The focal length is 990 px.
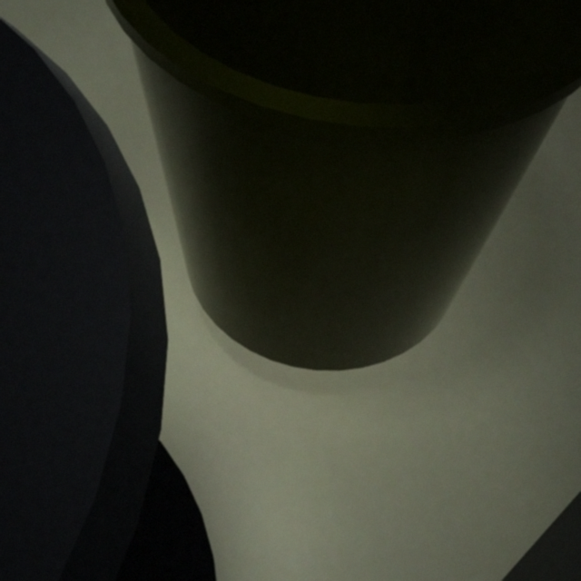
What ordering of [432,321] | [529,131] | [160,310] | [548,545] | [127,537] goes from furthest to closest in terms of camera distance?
[432,321] > [548,545] > [529,131] > [160,310] > [127,537]

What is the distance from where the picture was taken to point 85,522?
27.6 centimetres

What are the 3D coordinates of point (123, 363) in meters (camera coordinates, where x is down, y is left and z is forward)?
(0.022, 0.051, 0.299)

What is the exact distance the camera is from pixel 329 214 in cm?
54.5

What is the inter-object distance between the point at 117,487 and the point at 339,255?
314mm

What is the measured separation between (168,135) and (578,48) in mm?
231

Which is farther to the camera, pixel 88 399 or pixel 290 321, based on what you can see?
pixel 290 321

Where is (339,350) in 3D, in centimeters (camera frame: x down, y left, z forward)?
(4.3, -3.4, 70.0)

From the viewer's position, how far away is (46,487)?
280 mm

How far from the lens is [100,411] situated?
0.29 metres

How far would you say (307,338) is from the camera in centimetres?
68.5

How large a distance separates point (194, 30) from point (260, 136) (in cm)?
22.0

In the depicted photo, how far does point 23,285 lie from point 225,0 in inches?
17.28

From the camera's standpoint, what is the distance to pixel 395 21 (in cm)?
73.8

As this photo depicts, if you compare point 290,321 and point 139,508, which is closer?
point 139,508

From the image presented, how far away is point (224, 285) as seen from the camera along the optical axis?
671mm

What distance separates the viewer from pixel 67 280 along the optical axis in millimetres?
313

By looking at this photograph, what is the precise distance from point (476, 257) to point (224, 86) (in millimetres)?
276

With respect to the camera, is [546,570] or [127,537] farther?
[546,570]

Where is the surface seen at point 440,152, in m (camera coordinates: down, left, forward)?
(-0.070, -0.076, 0.499)

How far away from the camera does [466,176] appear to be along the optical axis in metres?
0.53

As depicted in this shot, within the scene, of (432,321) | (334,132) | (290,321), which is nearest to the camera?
(334,132)

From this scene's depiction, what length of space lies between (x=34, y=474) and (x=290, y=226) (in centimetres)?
30.5
